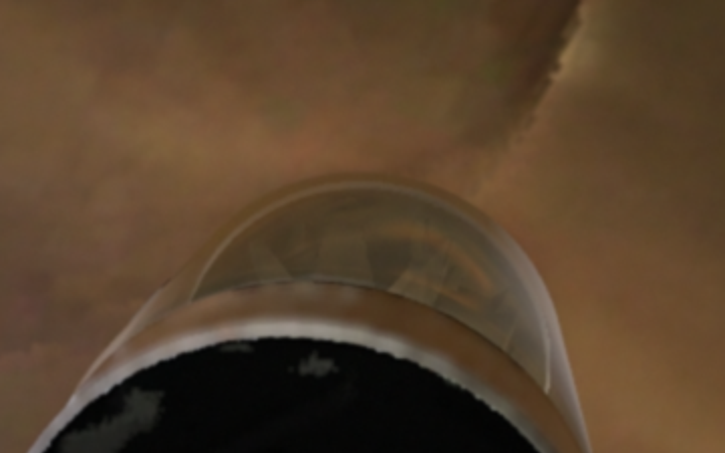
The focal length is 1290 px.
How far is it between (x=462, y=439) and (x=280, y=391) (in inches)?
0.77

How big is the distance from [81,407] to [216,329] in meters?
0.017

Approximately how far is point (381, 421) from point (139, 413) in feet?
0.084

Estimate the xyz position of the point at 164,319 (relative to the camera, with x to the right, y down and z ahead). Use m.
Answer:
(-0.023, 0.011, 0.150)

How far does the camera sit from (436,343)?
13.8cm

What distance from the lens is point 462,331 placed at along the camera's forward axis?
0.147 metres

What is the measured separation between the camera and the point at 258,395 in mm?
135

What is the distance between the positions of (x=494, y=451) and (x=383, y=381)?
0.014m

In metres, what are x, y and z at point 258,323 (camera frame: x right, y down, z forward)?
(-0.011, 0.010, 0.134)

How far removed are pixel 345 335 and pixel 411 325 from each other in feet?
0.035

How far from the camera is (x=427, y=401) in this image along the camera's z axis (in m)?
0.133

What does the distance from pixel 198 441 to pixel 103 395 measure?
0.037 feet

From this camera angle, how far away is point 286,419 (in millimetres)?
135

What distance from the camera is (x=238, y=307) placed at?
142 mm

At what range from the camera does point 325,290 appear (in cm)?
14.7

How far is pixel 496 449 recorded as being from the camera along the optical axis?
13.4cm

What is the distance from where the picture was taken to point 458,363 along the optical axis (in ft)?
0.442

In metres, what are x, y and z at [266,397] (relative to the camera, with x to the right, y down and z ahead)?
(-0.010, 0.018, 0.135)
